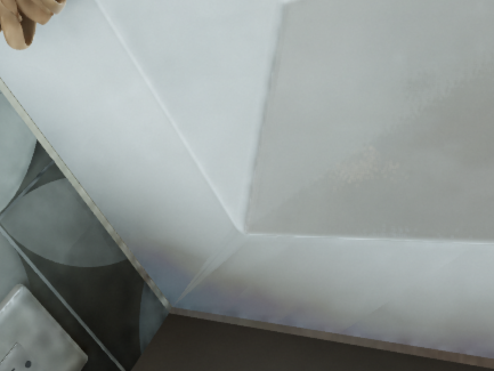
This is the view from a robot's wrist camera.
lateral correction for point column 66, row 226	left
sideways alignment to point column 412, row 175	right: 11 centimeters
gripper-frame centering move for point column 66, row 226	left: 8 centimeters, down: 14 centimeters
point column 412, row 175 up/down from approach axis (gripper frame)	down: 5 centimeters
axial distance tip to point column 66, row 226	30 centimeters
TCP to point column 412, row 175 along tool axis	20 centimeters
